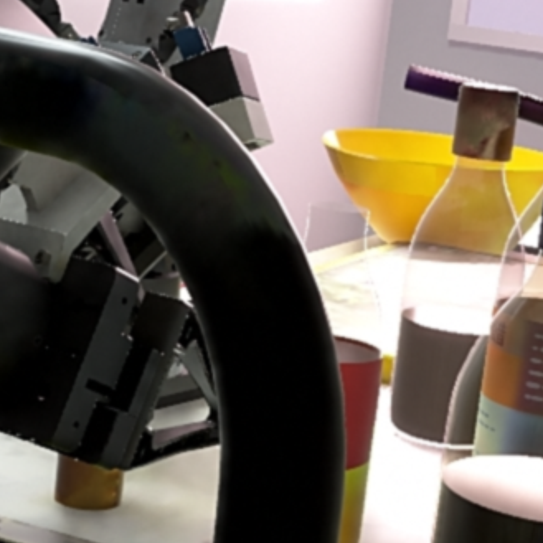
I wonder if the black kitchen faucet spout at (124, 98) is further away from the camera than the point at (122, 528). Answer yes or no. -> no
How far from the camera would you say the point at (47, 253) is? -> 564 millimeters
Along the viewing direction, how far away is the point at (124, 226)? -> 774 millimeters
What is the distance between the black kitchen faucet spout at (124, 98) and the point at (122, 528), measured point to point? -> 435 millimeters
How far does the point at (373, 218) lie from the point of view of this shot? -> 1494 millimeters
